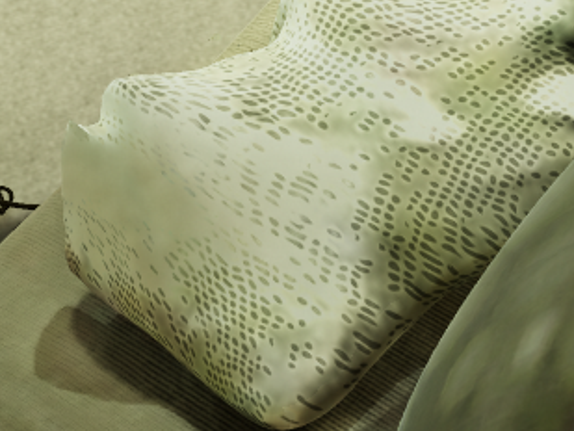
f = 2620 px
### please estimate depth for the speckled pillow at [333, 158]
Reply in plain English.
That's 7.1 feet.

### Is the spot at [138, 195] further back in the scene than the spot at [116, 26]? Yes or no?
no

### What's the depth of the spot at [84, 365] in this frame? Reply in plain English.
The depth is 7.2 feet.

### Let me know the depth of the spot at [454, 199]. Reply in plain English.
Estimated at 7.1 feet.

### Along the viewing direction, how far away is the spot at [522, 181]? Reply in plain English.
Roughly 7.2 feet from the viewpoint.

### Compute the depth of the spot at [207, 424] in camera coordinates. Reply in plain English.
Roughly 7.1 feet.

